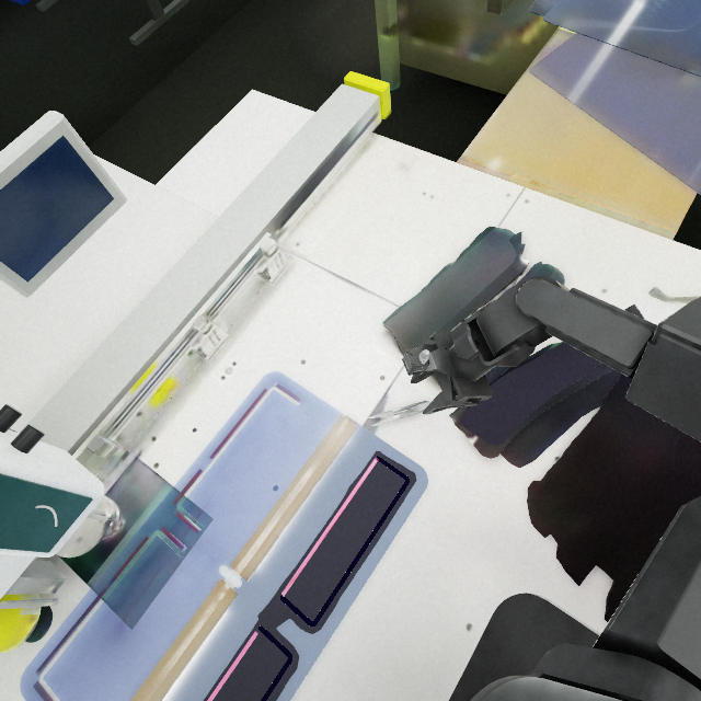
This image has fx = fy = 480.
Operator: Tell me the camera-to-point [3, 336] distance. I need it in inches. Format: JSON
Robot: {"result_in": 40.4}
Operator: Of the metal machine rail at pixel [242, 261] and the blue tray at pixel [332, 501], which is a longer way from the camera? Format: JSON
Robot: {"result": "metal machine rail"}
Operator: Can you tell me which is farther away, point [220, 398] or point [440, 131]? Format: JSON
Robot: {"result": "point [440, 131]"}
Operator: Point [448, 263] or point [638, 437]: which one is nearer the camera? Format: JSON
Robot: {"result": "point [638, 437]"}
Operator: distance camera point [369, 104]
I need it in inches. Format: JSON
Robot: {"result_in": 42.4}
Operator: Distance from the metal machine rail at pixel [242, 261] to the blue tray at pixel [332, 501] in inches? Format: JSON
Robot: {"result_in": 19.1}
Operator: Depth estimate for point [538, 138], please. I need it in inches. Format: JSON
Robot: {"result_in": 42.7}
